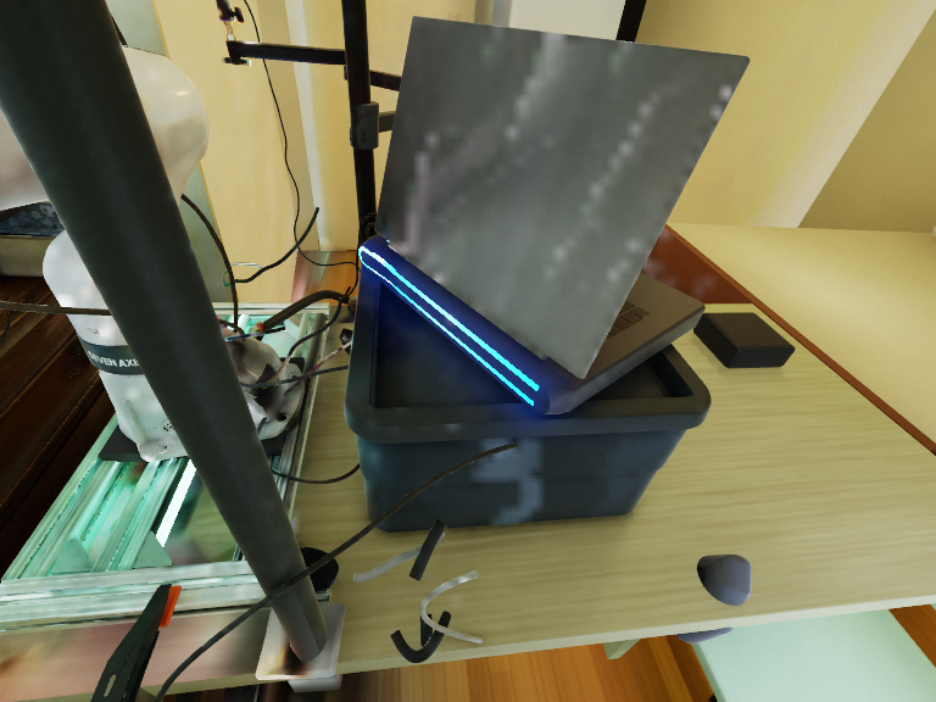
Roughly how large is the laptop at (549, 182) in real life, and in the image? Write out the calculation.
True size ~ 29.0 cm
Opposite edges: (511, 392), (576, 35)
Apparent size = sqrt((576 - 511)**2 + (392 - 35)**2) = 363 px
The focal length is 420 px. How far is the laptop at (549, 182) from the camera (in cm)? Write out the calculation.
Distance = focal length * true size / apparent size = 420 * 29.0 / 363 = 33.6 cm
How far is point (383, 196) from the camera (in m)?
0.527
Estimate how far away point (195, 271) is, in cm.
14.9
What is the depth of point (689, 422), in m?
0.395
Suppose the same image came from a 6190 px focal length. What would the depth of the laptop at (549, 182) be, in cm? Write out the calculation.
Distance = focal length * true size / apparent size = 6190 * 29.0 / 363 = 494.5 cm
